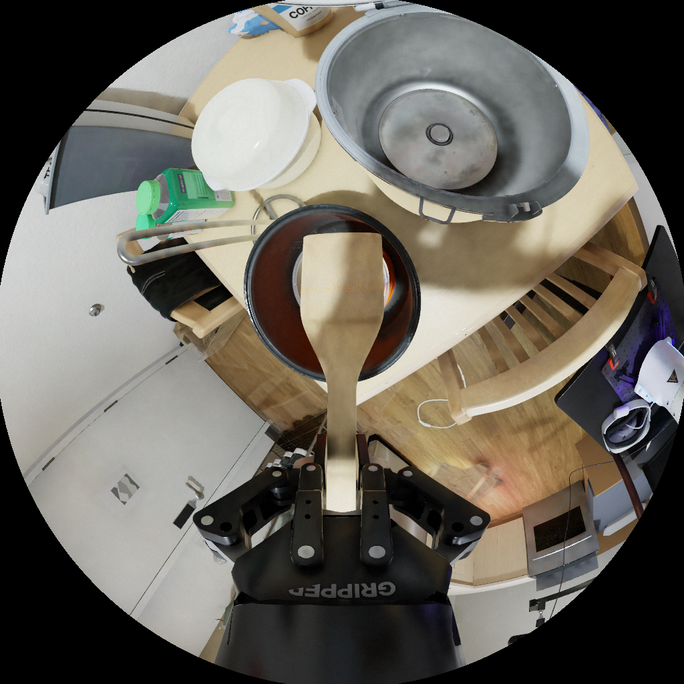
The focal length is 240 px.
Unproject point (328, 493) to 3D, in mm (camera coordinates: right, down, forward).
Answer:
(-10, 116, 157)

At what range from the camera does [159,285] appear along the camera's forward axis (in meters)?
0.458

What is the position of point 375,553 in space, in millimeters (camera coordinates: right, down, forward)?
(12, 75, 61)

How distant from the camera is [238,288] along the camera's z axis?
19.32 inches

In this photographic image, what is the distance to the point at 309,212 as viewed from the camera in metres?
0.246

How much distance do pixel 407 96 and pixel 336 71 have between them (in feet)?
0.471

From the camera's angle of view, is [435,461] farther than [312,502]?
Yes

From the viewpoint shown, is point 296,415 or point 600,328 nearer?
point 600,328

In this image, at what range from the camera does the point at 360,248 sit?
17.3 cm

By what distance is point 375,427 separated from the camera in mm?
1626

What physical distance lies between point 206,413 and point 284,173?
181.1 centimetres

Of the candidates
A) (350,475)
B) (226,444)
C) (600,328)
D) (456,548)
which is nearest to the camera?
(456,548)

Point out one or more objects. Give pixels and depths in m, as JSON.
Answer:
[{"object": "white plastic container", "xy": [311, 133], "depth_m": 0.272}, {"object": "green lidded bottle", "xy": [186, 190], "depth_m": 0.280}, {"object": "wooden chair", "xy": [575, 348], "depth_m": 0.260}, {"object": "wooden spatula", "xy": [348, 330], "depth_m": 0.168}, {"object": "round white kitchenware", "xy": [239, 157], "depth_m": 0.232}]

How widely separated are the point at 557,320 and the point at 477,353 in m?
0.532

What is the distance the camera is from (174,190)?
258mm

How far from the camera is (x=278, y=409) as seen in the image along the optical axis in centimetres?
183.2

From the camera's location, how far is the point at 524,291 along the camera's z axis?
1.084 feet

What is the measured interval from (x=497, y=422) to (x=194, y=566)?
7.378 feet
